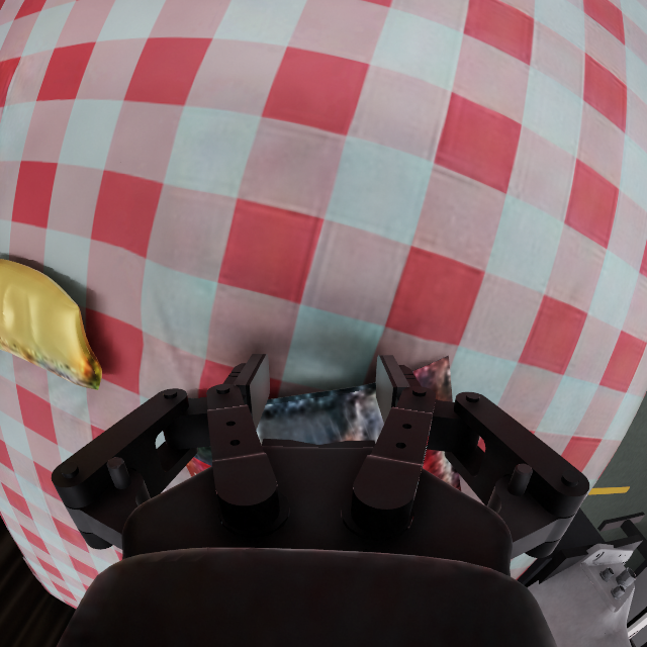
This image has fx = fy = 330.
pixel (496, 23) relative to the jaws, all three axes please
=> right by 9.4 cm, up by 19.2 cm, forward by 0.8 cm
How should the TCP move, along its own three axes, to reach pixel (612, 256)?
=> right by 17.5 cm, up by 6.5 cm, forward by 1.0 cm
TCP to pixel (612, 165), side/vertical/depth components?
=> right by 17.3 cm, up by 12.2 cm, forward by 1.0 cm
